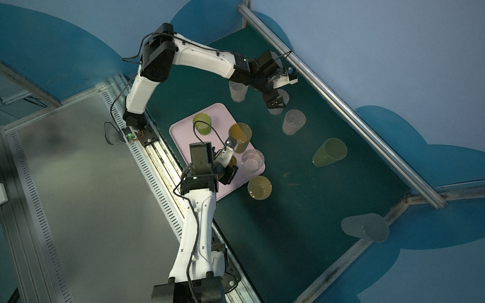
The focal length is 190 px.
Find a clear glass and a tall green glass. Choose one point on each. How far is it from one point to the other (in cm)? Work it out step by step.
Clear glass: pixel (256, 162), depth ~ 75.7 cm
Tall green glass: pixel (330, 148), depth ~ 72.5 cm
Difference across the image ~ 29.0 cm
Depth difference = 75.7 - 72.5 = 3.2 cm
Straight-line distance = sqrt(difference across the image**2 + depth difference**2) = sqrt(29.0**2 + 3.2**2) = 29.2 cm
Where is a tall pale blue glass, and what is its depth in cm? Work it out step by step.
Location: (371, 230)
Edges: (362, 239), (368, 213)
Apparent size = sqrt((368 - 362)**2 + (239 - 213)**2) = 27 px
Actual size ~ 8.6 cm
Distance from the camera = focal length * actual size / apparent size = 190 * 8.6 / 27 = 60.5 cm
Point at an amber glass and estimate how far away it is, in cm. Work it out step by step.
Location: (260, 185)
Edges: (247, 187), (271, 187)
Apparent size = 271 - 247 = 24 px
Actual size ~ 8.5 cm
Distance from the camera = focal length * actual size / apparent size = 190 * 8.5 / 24 = 67.3 cm
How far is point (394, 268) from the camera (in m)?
0.556
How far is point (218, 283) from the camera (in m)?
0.248
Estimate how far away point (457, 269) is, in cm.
42.4
